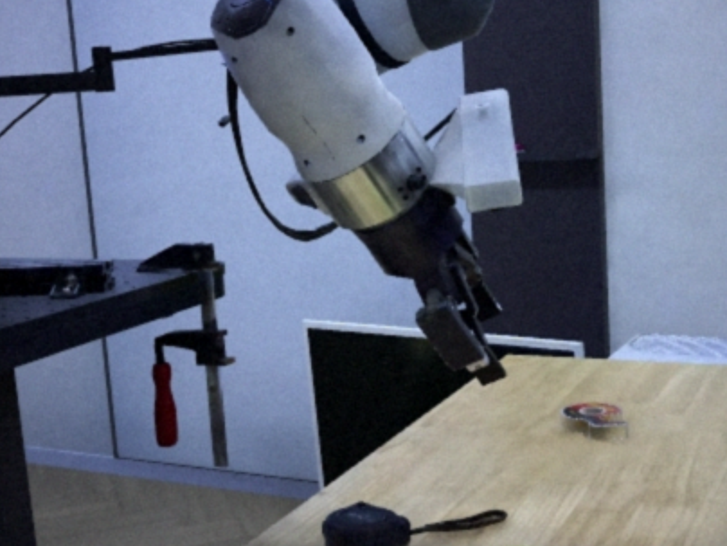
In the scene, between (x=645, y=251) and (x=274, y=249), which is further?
(x=274, y=249)

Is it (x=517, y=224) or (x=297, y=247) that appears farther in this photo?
(x=297, y=247)

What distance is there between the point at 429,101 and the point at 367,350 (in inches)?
23.61

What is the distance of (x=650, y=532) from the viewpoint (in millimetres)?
873

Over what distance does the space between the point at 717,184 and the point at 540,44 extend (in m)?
0.49

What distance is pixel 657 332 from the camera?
93.19 inches

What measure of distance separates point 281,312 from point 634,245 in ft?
3.10

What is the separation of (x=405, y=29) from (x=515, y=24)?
1710 mm

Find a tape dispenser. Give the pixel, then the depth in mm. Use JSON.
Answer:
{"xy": [576, 415], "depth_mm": 1149}

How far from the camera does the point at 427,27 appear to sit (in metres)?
0.74

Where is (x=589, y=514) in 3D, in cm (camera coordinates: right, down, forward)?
(19.4, 20.7, 91.9)

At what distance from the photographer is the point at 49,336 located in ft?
3.23

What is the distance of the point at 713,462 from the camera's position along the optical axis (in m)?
1.02

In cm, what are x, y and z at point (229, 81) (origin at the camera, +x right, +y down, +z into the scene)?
(-9.3, -13.2, 74.3)

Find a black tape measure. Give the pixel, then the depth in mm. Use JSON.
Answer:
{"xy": [394, 530], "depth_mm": 844}

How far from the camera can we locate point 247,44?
68.3cm

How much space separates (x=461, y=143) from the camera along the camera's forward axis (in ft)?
2.51

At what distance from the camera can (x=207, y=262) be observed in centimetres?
116.9

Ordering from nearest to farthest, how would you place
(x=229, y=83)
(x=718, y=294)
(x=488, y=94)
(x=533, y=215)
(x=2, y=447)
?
(x=229, y=83) < (x=488, y=94) < (x=2, y=447) < (x=718, y=294) < (x=533, y=215)
